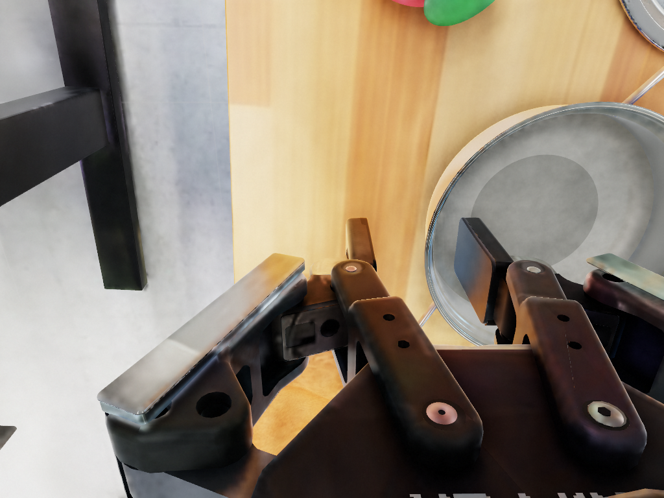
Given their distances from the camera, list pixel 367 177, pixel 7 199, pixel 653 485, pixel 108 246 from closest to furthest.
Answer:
1. pixel 653 485
2. pixel 367 177
3. pixel 7 199
4. pixel 108 246

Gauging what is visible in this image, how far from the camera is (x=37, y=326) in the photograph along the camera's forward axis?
911mm

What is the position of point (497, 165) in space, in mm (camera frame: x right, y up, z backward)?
(64, 32, -181)

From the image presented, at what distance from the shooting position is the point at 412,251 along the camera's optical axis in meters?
0.20

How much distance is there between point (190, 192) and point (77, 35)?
0.889 feet

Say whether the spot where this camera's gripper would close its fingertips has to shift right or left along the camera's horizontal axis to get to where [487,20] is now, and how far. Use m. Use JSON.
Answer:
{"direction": "right", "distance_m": 0.025}

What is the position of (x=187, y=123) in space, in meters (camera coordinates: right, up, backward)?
(-0.228, 0.199, -0.741)

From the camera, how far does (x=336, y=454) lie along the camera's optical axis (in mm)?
73

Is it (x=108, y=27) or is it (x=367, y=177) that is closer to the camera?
(x=367, y=177)

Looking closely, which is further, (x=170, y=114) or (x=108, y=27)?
(x=170, y=114)

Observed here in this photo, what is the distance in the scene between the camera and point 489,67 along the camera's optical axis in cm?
16.7

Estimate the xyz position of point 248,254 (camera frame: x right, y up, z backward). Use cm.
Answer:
(-3.6, -0.2, -20.0)

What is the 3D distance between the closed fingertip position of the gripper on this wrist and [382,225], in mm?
26

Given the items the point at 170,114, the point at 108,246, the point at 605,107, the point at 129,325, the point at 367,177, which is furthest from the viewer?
the point at 129,325

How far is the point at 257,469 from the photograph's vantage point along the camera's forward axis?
78mm

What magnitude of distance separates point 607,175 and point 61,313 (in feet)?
3.16

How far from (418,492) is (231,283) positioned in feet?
2.71

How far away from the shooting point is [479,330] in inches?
7.34

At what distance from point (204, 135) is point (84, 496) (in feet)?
3.12

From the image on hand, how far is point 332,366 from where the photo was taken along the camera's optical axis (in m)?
0.24

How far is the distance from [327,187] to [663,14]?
0.425 ft

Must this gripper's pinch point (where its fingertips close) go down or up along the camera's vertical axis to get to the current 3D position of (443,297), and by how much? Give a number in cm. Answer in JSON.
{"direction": "down", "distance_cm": 2.2}

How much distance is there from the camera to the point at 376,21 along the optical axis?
0.16 meters

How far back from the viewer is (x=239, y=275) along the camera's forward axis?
20.4cm

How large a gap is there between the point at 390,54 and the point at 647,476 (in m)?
0.14

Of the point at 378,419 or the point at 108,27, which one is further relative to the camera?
the point at 108,27

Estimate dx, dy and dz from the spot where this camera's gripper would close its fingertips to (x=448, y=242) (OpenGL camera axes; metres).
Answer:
(0.020, -0.001, -0.025)
